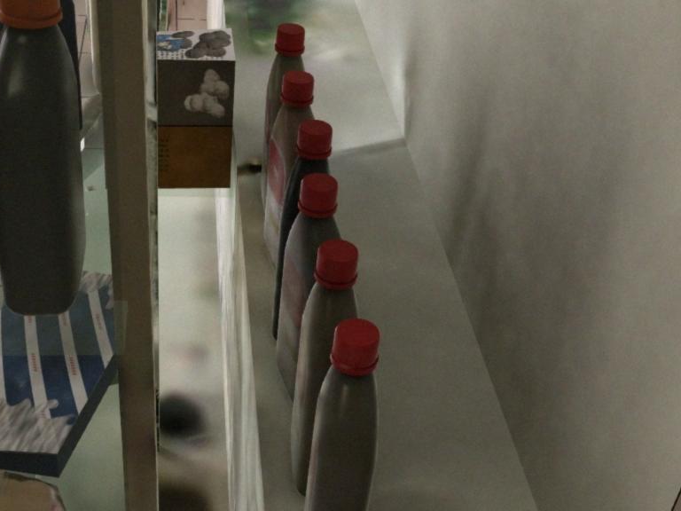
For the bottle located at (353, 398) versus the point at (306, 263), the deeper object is the point at (306, 263).
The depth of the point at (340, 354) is 84.7 cm.
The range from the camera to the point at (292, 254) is 107.9 cm.
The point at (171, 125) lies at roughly 156.0 cm from the camera.
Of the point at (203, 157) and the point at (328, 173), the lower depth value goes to the point at (328, 173).
